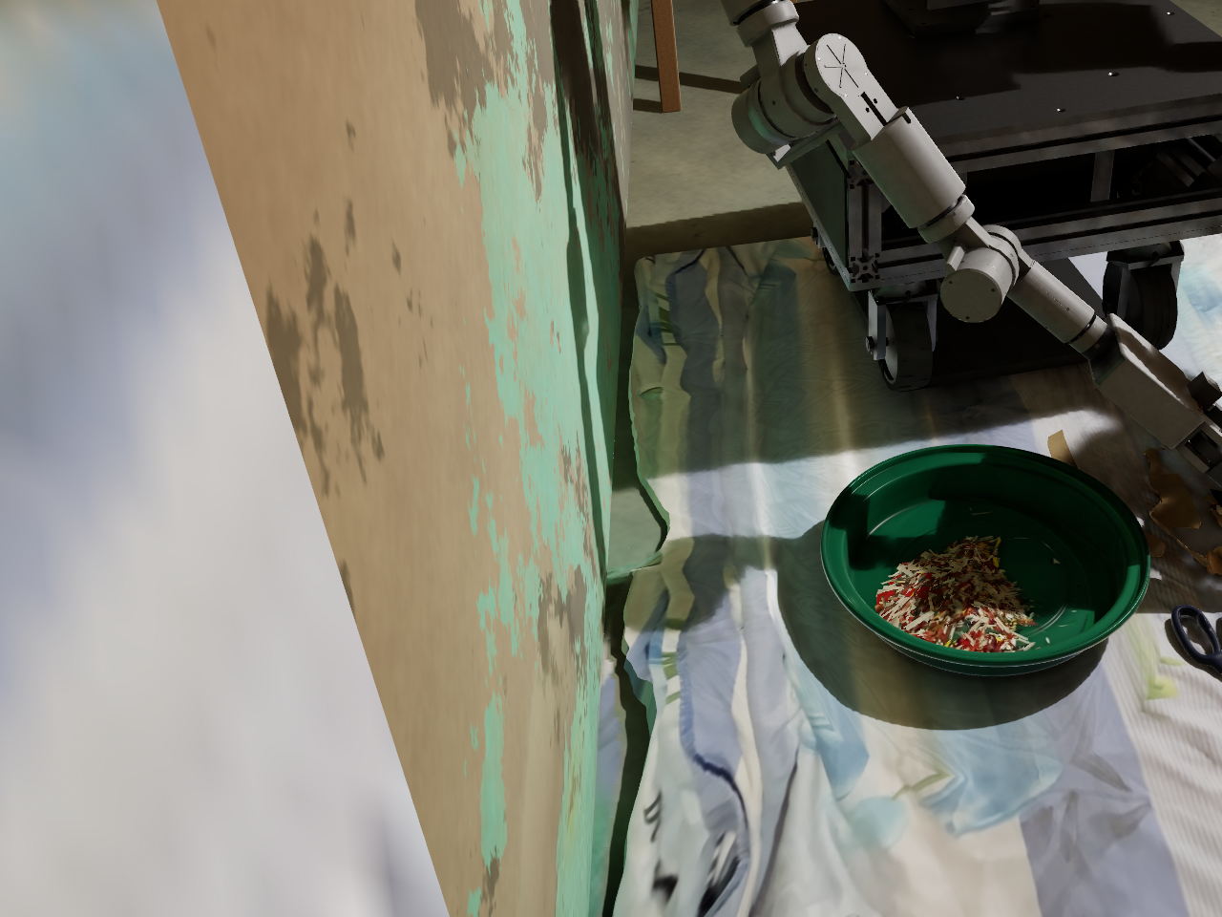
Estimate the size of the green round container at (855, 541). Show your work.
Actual size ≈ 35.3 cm
Opposite edges: (822, 560), (1150, 560)
Size in pixels = 1150 - 822 = 328 px
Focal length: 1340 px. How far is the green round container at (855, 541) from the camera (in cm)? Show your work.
Depth = focal length × actual size / size in pixels = 1340 × 35.3 / 328 = 144.2 cm
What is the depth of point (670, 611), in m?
1.528
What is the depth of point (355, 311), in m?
0.619
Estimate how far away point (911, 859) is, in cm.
124.6
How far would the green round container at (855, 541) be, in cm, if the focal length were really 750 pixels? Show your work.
Depth = focal length × actual size / size in pixels = 750 × 35.3 / 328 = 80.7 cm
